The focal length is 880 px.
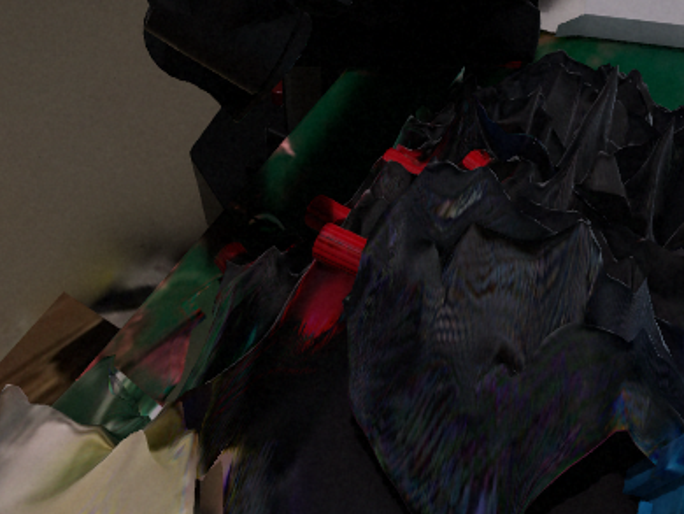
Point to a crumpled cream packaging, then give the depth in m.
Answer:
[65, 490], 0.859 m

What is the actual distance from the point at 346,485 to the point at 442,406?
115 mm

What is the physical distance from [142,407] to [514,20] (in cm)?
68.1

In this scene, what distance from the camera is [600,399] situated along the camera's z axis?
737 mm

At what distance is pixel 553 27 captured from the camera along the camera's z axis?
123.3 centimetres

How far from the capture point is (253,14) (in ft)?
2.252

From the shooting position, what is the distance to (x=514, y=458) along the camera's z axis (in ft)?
2.419

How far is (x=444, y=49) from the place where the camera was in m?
1.168

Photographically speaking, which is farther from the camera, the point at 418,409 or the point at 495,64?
the point at 495,64

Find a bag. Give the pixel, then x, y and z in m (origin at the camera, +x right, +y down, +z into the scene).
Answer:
[462, 320], at (0.102, 0.055, 0.764)

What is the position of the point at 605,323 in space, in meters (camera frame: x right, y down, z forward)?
(0.227, 0.059, 0.775)

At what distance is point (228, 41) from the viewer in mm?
694

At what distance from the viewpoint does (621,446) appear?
808mm

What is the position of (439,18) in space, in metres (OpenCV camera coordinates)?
(0.125, -0.307, 1.196)

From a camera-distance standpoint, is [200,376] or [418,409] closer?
[418,409]

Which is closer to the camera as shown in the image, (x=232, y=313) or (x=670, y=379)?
(x=670, y=379)

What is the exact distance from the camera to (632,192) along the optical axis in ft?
3.012

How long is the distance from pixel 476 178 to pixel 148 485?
0.410 meters

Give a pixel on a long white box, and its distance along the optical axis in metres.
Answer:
[586,2], 1.203 metres

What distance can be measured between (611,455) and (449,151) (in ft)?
1.221
